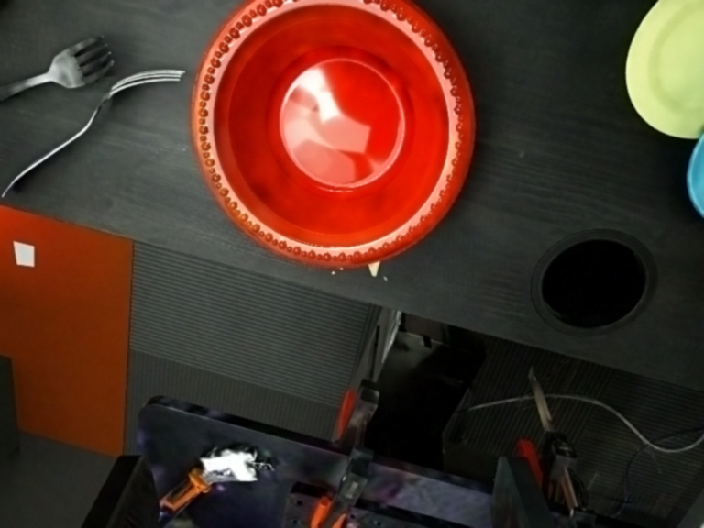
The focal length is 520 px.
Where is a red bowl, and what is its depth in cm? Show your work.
Position in the image: (365, 125)
Edge pixels: (192, 133), (474, 133)
Apparent span = 474 − 192 = 282 px
Physical span ≈ 17.8 cm
Depth = focal length × physical span ÷ apparent span = 520 × 17.8 ÷ 282 = 32.8 cm
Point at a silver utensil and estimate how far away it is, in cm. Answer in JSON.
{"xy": [114, 90], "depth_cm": 35.6}
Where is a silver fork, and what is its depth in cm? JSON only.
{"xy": [64, 66], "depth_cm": 37.6}
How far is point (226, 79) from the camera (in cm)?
32.0
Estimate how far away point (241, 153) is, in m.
0.351
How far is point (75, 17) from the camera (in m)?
0.364
